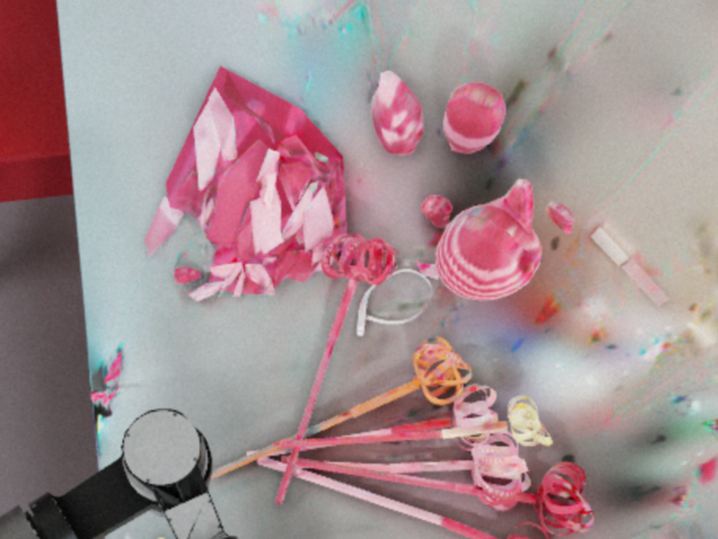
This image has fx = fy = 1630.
> Determine the distance from the red paper flower near (556,511) to the point at (46,288). Give it in m. Roughly is fine. Just the number.
1.2
> Give the depth of the paper scrap near (245,170) relative to the camera. Give it in m. Roughly is fine. Just the number.
2.0
> Which is closer to the camera if you compare the orange paper flower near (446,381) and the point at (7,454)?
orange paper flower near (446,381)
> Tell me which of the point at (244,96) and the point at (46,288) sits nearer to the lens.
point at (244,96)
